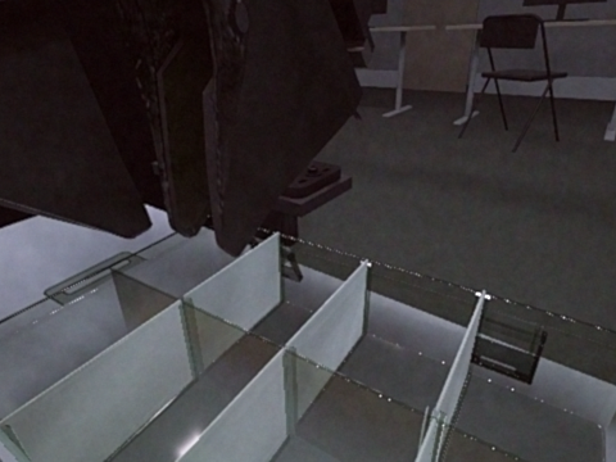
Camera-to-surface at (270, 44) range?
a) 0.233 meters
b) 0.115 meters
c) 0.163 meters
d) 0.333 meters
b
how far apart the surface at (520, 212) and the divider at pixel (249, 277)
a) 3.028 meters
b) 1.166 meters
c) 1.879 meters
c
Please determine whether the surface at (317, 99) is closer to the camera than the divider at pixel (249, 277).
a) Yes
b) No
a
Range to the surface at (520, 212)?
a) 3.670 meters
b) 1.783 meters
b
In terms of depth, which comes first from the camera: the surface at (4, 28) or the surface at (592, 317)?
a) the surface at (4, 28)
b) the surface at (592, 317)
a
